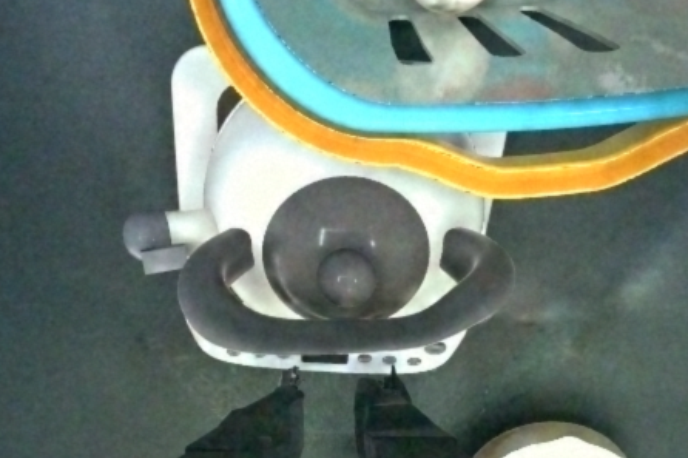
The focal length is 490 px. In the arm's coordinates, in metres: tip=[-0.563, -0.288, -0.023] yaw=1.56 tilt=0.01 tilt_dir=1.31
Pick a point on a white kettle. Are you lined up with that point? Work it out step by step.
White kettle: pixel (230, 222)
Spot straight below the gripper: (331, 350)
Gap right in the image ≈ -0.037 m
Gap up in the image ≈ 0.011 m
Image right, in the arm's axes = (cos(yaw), sin(yaw)) = (cos(1.56), sin(1.56)) = (0.011, 1.000)
Image up, in the arm's axes = (-sin(yaw), cos(yaw)) = (-1.000, 0.011)
Move = gap right × image right + gap up × image up = -0.037 × (0.011, 1.000) + 0.011 × (-1.000, 0.011) = (-0.011, -0.037) m
Goal = tip + move = (-0.563, -0.288) + (-0.011, -0.037) = (-0.574, -0.325) m
Distance to move = √((-0.011)² + (-0.037)²) = 0.039 m
Lined up (within 0.02 m)? 0.039 ≥ 0.02, so no
